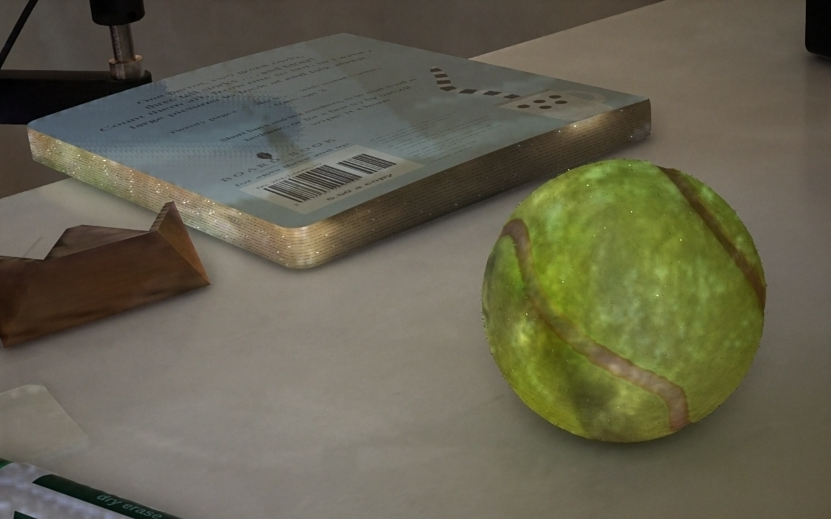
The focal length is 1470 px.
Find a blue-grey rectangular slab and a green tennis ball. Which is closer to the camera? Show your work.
Blue-grey rectangular slab: pixel (307, 184), depth: about 47.2 cm
Green tennis ball: pixel (630, 285), depth: about 30.1 cm
Compare the depths: 30.1 < 47.2
Closer: green tennis ball
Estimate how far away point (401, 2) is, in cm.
104.0
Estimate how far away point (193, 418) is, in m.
0.36
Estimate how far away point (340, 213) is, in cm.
44.7
